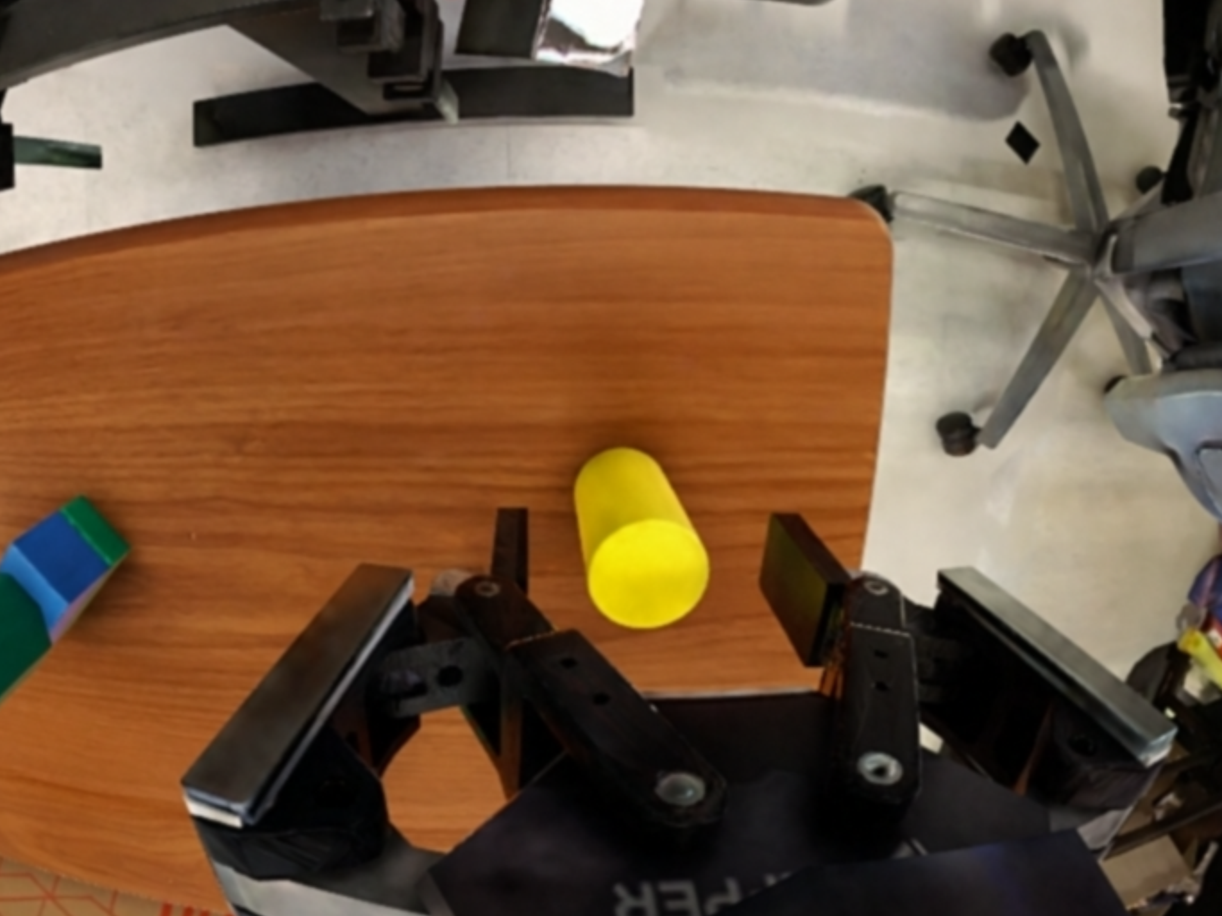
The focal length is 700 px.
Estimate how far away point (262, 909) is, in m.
0.07
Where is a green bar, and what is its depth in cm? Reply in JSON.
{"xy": [102, 535], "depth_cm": 21.8}
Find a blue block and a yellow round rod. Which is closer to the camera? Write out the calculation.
Blue block: at (58, 546), depth ~ 19.7 cm
Yellow round rod: at (632, 526), depth ~ 16.1 cm
Compare the depths: 16.1 < 19.7
Closer: yellow round rod
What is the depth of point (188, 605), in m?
0.24
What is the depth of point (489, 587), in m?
0.12
